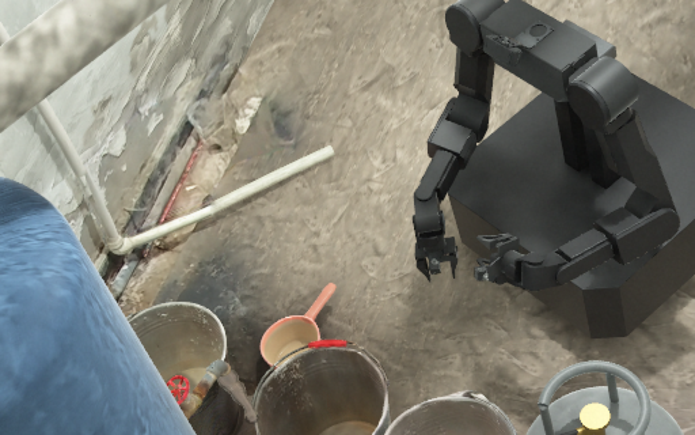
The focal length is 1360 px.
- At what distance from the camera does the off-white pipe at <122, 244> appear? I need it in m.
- approx. 3.89m
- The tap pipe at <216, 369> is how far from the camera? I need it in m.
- approx. 2.92m
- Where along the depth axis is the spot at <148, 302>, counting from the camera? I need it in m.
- approx. 3.89m
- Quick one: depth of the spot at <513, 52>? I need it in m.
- approx. 2.94m
